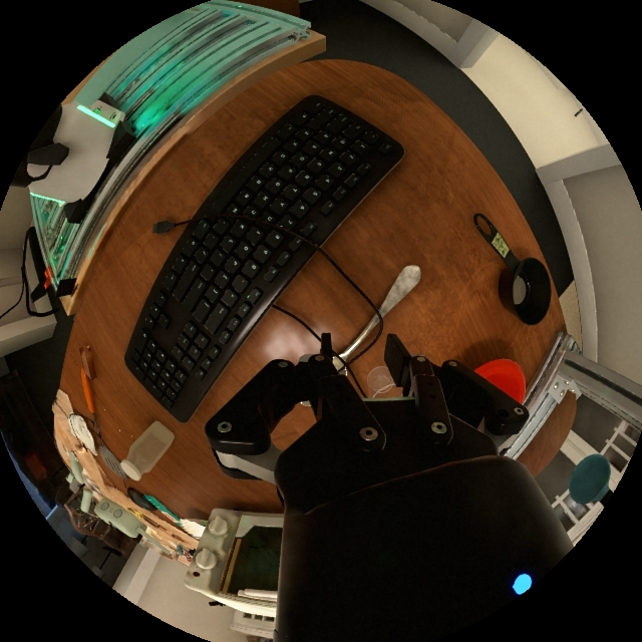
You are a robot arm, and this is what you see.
**how far the black measuring cup at (531, 303) from the black keyboard at (173, 360)
Answer in cm. Reply in plain English.**
distance from the black measuring cup at (531, 303) to the black keyboard at (173, 360) is roughly 48.5 cm

**How far back from the lens is the black measuring cup at (531, 303)? Answer in cm. Reply in plain English.**
Along the camera's viewing axis, the black measuring cup at (531, 303) is 23.3 cm out.

**Say which is nearer to the lens: the black keyboard at (173, 360) or pixel (178, 463). Reply in plain English.**
Between pixel (178, 463) and the black keyboard at (173, 360), the nearer to the camera turns out to be the black keyboard at (173, 360).

**How far is pixel (149, 329) from me, looking through this camera? Answer in cm. Reply in plain English.**
From the lens, pixel (149, 329) is about 24.3 cm away.

**What depth would a depth sensor at the camera report for pixel (67, 370)? Answer in cm. Reply in plain English.**
In this image, the depth of pixel (67, 370) is roughly 28.8 cm.

**Distance from camera: which is greater, pixel (355, 320) or pixel (174, 420)? Reply in plain English.**
Depth comparison of pixel (355, 320) and pixel (174, 420): the farther is pixel (174, 420).

**Please tell me the depth of pixel (269, 90) as seen from the camera. Answer in cm. Reply in plain English.**
The z-distance from the camera to pixel (269, 90) is 19.2 cm.

